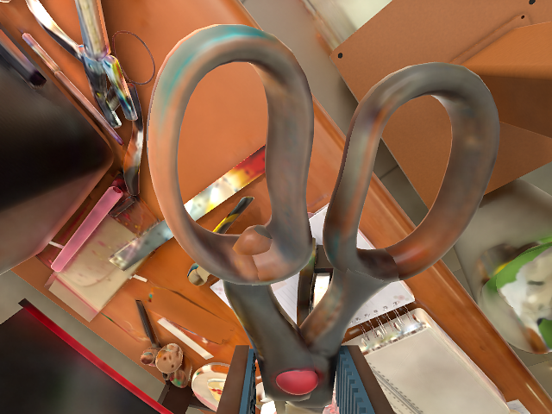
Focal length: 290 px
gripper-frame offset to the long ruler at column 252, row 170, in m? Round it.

0.04 m to the left, 0.09 m up, 0.21 m forward

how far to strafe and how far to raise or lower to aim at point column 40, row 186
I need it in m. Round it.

0.21 m to the left, 0.07 m up

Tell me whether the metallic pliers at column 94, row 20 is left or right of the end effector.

left

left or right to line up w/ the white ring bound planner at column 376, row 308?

right

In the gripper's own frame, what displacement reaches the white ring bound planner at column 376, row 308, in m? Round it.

0.12 m to the right, 0.08 m down, 0.23 m forward

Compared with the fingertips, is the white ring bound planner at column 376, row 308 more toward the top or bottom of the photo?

top

